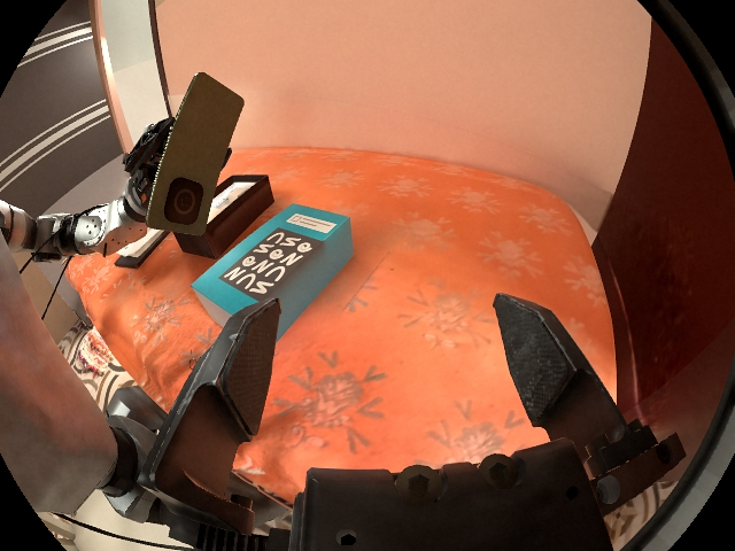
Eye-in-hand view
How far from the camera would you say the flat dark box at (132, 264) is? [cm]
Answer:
39.9 cm
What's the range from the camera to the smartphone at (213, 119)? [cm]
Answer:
22.4 cm
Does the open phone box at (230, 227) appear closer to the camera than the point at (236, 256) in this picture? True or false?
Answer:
false
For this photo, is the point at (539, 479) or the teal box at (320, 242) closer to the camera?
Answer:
the point at (539, 479)
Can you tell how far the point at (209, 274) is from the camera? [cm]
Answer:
28.2 cm
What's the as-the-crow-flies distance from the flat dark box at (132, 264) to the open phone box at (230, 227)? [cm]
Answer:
22.5 cm
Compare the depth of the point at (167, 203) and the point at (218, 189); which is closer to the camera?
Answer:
the point at (167, 203)
